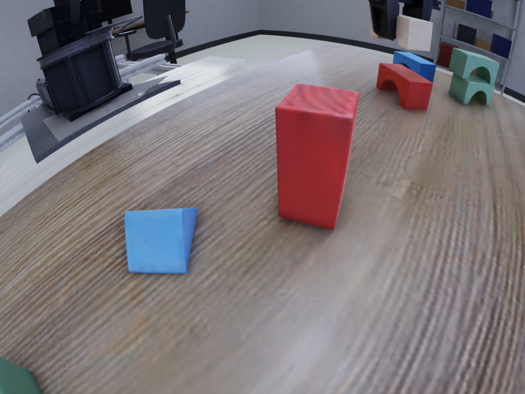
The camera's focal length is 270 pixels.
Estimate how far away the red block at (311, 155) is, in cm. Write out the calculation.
Actual span ≈ 2.9 cm
Edge pixels: (276, 150), (349, 161)
Apparent span = √((349 - 276)² + (161 - 150)²) = 74 px
Depth = focal length × actual span / apparent span = 270 × 2.9 / 74 = 10.6 cm
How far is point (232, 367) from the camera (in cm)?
8.2
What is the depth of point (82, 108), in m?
0.235
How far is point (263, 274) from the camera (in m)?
0.110
